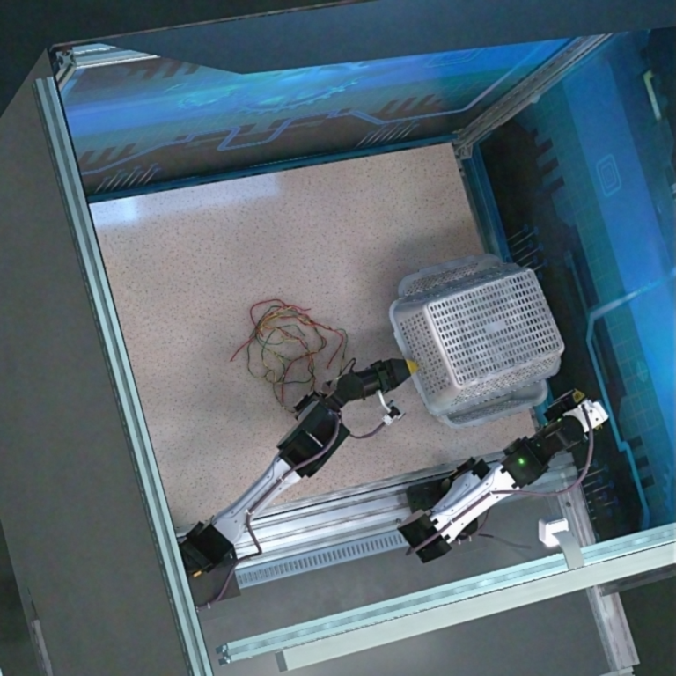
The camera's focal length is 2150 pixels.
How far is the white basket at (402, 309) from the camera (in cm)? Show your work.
Physical size ≈ 26.9 cm
Opposite edges: (456, 278), (499, 395)
Apparent size = sqrt((499 - 456)^2 + (395 - 278)^2) = 125 px
Distance = focal length * physical size / apparent size = 2150 * 26.9 / 125 = 462.7 cm
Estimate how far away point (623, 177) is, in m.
4.356
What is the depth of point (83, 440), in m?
3.733
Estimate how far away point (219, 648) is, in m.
3.354
